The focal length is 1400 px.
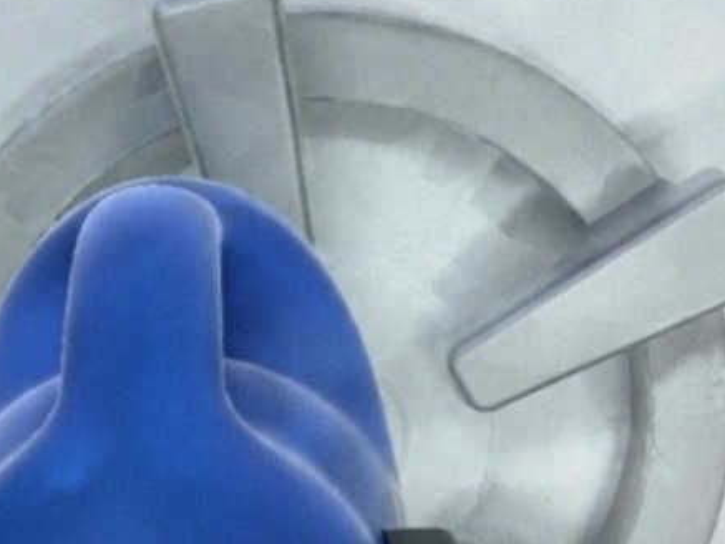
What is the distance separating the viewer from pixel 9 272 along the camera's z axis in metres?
0.207

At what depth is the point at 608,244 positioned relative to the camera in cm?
20.4

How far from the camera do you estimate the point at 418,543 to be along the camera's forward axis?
122 millimetres

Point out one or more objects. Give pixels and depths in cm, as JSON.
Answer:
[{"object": "blue detergent bottle", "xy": [208, 533], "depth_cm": 9.7}]

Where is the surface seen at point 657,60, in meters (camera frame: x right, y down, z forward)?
(0.045, -0.032, 0.222)

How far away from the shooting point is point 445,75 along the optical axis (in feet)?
0.679

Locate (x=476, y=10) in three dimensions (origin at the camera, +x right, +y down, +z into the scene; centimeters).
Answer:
(1.7, -4.0, 21.7)

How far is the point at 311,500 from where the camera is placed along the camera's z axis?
103 millimetres

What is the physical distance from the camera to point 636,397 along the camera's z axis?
0.750ft

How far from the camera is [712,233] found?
20.1cm

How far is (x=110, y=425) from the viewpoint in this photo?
10.1 centimetres
